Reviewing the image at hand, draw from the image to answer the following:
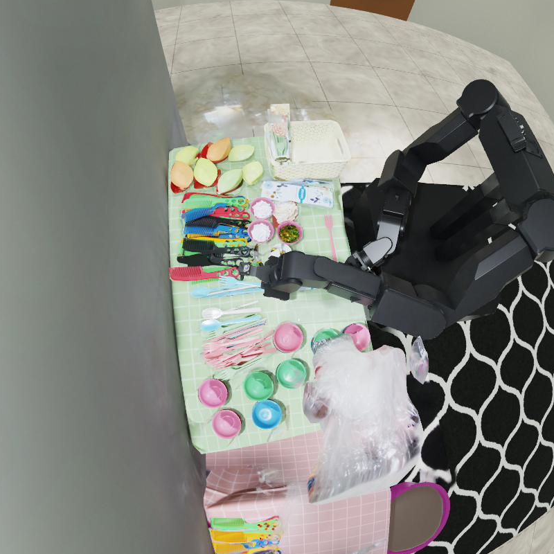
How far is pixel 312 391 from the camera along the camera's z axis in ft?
1.94

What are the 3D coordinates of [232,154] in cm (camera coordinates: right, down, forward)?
(-15.5, -43.3, 98.2)

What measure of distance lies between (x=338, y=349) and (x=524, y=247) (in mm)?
478

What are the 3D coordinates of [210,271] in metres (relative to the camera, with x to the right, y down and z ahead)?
(-0.195, -0.019, 0.862)

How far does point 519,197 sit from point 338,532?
1.04 meters

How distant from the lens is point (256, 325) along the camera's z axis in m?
0.81

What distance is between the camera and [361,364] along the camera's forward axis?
61.3 cm

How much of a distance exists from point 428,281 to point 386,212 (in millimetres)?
412

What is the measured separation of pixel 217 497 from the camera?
69.6cm

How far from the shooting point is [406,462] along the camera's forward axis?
1.689 feet

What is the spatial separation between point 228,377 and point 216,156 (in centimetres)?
72.3

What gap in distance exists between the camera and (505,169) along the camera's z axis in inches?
21.25

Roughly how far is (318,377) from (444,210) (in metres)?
0.99

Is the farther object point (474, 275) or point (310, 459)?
point (310, 459)

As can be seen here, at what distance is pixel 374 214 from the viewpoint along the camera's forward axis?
1.11 meters

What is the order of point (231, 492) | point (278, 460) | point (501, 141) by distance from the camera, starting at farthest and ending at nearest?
1. point (278, 460)
2. point (231, 492)
3. point (501, 141)

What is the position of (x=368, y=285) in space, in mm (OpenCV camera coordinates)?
(192, 16, 603)

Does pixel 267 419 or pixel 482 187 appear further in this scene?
pixel 482 187

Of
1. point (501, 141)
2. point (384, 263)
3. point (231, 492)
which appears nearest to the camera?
point (501, 141)

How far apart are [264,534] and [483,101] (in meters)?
1.36

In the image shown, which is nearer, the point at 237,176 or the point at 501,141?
the point at 501,141

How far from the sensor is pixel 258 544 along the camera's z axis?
24.55 inches

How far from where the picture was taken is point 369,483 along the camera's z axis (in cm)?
51.3
